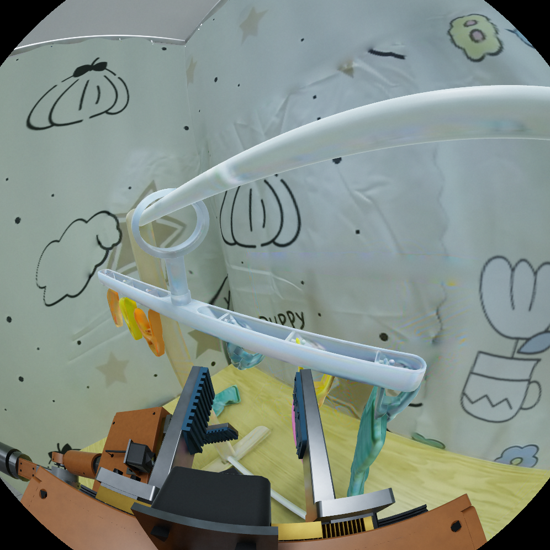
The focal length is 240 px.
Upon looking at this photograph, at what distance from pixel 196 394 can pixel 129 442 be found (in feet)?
0.485

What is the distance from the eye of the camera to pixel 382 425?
0.138 meters

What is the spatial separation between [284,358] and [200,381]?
0.058 metres

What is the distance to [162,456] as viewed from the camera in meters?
0.066

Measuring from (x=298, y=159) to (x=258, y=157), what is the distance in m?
0.016

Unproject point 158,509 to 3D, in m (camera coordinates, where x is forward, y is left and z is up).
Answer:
(0.024, 0.021, -0.043)

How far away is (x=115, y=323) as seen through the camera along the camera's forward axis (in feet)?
0.897

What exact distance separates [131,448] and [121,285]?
175 mm

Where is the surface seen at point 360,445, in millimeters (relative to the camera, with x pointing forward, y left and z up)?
(153, -72, -143)

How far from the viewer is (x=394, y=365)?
127mm

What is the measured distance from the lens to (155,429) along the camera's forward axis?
197 mm

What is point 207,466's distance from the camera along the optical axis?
0.336 meters

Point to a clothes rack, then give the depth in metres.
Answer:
(476, 122), 0.031 metres

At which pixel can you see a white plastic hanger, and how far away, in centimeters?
(234, 331), 15.9 centimeters

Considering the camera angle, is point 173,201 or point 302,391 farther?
point 173,201

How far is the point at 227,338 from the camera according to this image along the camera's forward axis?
0.165 m

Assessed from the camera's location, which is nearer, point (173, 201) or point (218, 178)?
point (218, 178)

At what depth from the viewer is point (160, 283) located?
0.252 m

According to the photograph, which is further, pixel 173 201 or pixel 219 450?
pixel 219 450
